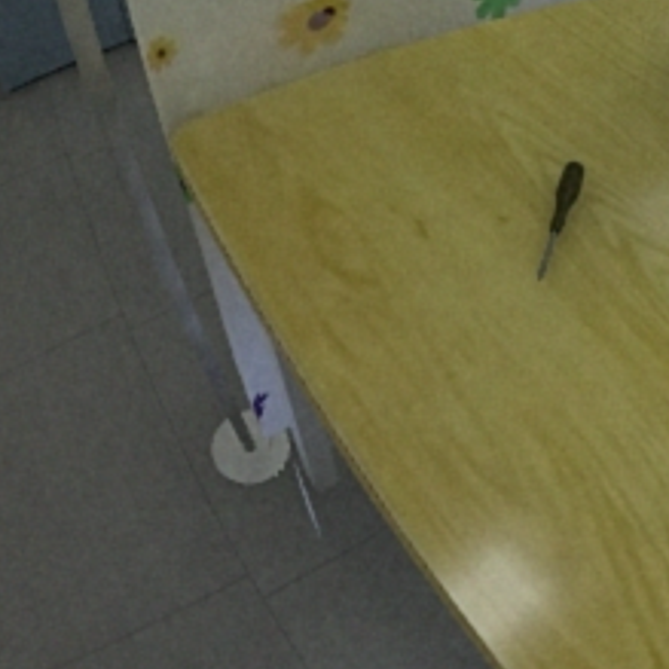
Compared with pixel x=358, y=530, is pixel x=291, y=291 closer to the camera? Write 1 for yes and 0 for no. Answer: 1
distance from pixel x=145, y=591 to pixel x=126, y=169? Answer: ~0.748 meters
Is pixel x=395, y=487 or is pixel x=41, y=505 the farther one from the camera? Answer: Pixel x=41, y=505
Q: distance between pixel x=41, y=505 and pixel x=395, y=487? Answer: ~0.983 meters
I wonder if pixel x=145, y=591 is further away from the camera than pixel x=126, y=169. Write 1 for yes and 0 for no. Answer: 1
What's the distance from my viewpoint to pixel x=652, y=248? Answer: ~0.358 meters
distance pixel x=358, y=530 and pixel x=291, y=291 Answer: ~0.741 meters
